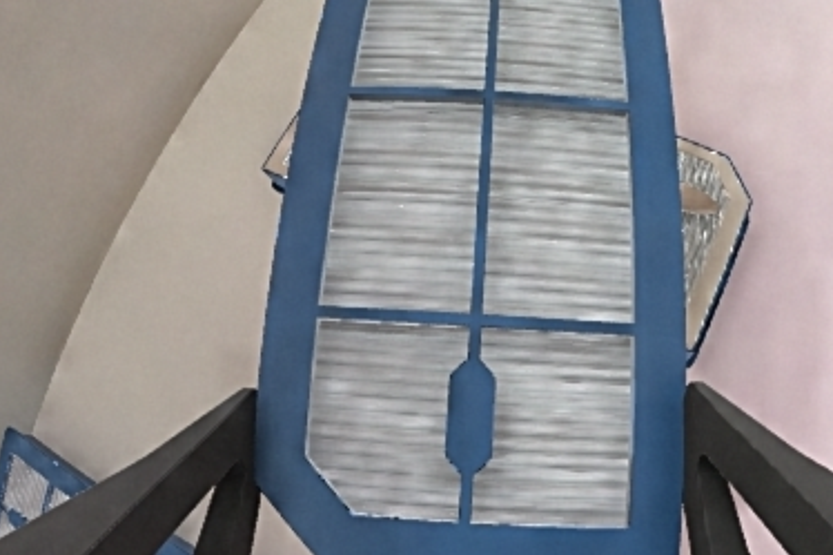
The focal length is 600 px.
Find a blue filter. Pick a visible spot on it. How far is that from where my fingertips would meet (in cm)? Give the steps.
Where the fingertips would meet: at (470, 410), depth ≈ 11.7 cm
Blue filter: at (437, 192), depth ≈ 12.7 cm
Ahead = object depth − fingertip depth = 12.7 − 11.7 = 1.0 cm
Right of the fingertips ≈ -0.7 cm
Down from the fingertips ≈ -4.6 cm
Straight-line distance = √(ahead² + right² + down²) = √(1.0² + (-0.7)² + (-4.6)²) = 4.8 cm
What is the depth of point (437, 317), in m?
0.118
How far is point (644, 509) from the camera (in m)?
0.111
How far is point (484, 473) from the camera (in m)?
0.115
